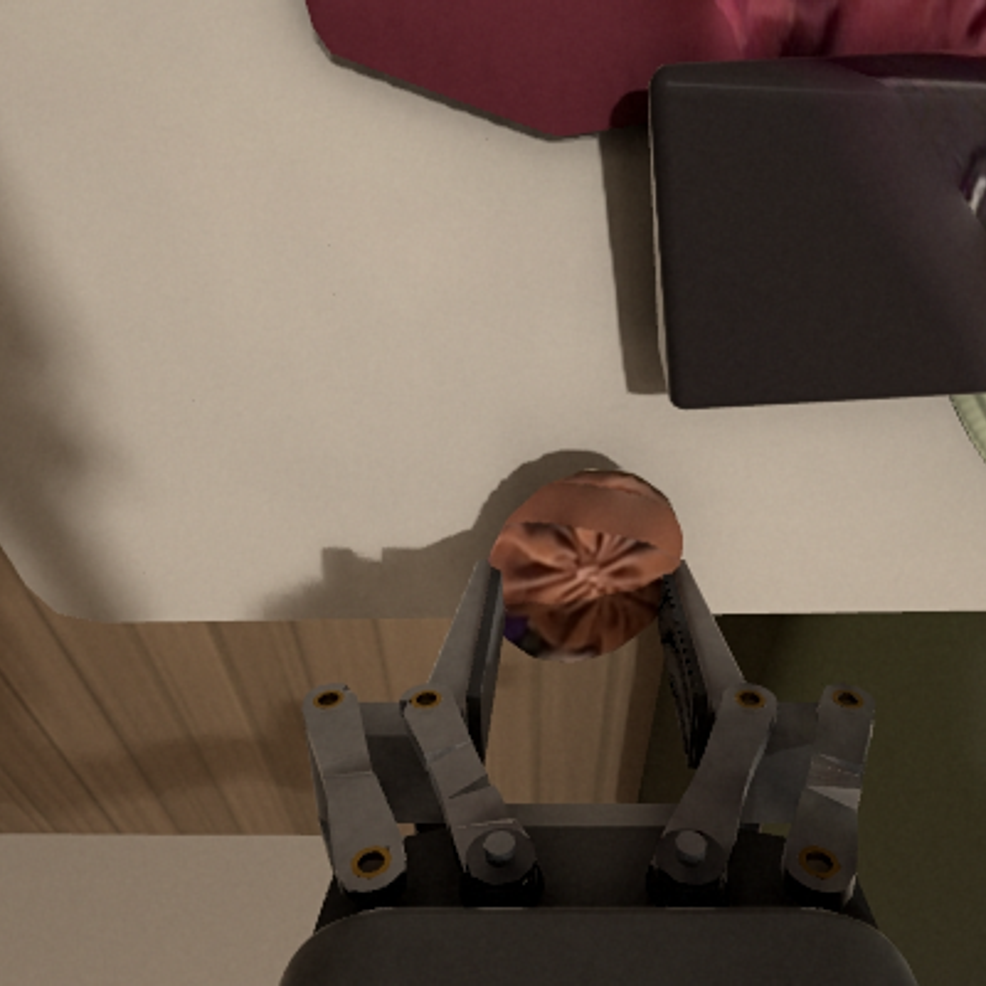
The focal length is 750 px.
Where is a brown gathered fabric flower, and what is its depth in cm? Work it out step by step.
Position in the image: (597, 536)
Edge pixels: (503, 592), (682, 532)
Apparent span = sqrt((682 - 503)^2 + (592 - 532)^2) = 189 px
True span ≈ 5.4 cm
Distance from the camera = focal length * true span / apparent span = 750 * 5.4 / 189 = 21.4 cm
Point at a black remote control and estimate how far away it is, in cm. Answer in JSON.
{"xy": [861, 240], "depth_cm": 15.7}
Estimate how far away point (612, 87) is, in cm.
15.6
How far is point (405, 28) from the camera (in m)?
0.148
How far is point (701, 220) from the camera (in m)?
0.151
